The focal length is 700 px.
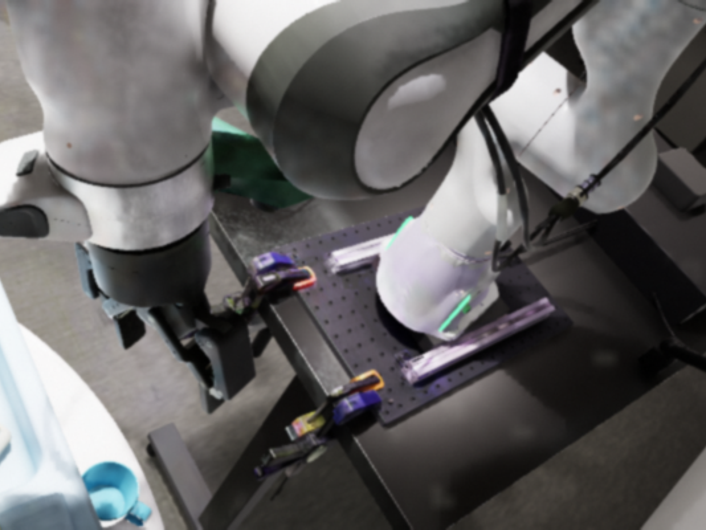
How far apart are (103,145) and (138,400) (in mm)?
1680

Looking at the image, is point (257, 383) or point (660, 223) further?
point (257, 383)

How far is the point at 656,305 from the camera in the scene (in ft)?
4.401

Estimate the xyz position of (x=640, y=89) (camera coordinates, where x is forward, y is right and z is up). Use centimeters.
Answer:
(68.8, 28.1, 17.1)

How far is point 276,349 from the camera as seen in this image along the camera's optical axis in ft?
7.130

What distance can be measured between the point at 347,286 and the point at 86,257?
587mm

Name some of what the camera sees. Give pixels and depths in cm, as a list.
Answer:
- dark grey box (697,180): 142.3 cm

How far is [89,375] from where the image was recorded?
1.878m

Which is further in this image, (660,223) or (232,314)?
(660,223)

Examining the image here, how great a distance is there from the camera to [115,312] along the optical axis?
0.484 meters

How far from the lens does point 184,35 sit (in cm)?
31.7

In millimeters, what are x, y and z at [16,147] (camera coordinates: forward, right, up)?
(393, -193, 67)

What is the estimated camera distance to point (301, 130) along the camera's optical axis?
291 millimetres

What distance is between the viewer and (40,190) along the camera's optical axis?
36.0cm

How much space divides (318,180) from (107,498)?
20.54 inches

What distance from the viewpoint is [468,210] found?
0.843 m

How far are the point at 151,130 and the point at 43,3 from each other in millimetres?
74

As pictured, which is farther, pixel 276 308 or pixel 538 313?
pixel 538 313
